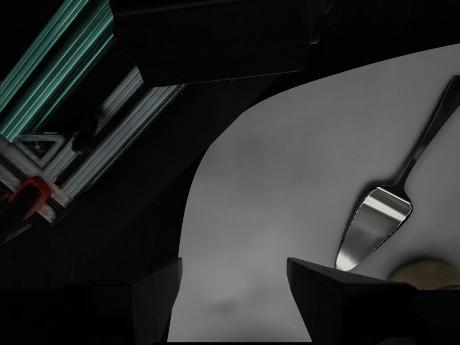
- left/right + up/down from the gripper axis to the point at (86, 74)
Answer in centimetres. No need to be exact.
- left: 14 cm and up: 12 cm
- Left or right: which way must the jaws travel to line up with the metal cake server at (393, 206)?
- right
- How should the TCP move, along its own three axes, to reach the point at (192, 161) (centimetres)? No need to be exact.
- left: 4 cm, up: 4 cm and forward: 14 cm
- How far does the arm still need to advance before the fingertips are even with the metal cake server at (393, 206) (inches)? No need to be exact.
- 5 in
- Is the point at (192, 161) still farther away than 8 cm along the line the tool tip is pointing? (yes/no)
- yes
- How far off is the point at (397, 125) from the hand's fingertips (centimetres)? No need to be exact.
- 22 cm
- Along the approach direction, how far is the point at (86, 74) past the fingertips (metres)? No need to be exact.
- 0.14 m
